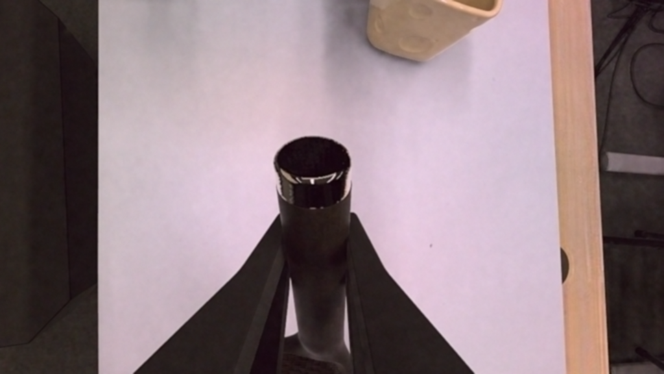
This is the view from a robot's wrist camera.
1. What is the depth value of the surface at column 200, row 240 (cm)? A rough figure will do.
The range from the camera to the surface at column 200, row 240 is 34 centimetres.
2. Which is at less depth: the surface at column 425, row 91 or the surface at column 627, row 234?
Between the surface at column 425, row 91 and the surface at column 627, row 234, the one more in the foreground is the surface at column 425, row 91.
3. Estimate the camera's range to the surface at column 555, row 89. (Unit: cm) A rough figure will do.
In camera coordinates, the surface at column 555, row 89 has a depth of 50 centimetres.
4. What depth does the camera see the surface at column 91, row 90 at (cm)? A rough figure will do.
Seen from the camera, the surface at column 91, row 90 lies at a depth of 81 centimetres.
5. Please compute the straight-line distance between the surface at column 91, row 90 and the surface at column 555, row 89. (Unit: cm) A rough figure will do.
The distance separating the surface at column 91, row 90 and the surface at column 555, row 89 is roughly 87 centimetres.
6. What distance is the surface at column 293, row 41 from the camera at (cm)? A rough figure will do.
The z-distance from the camera to the surface at column 293, row 41 is 38 centimetres.
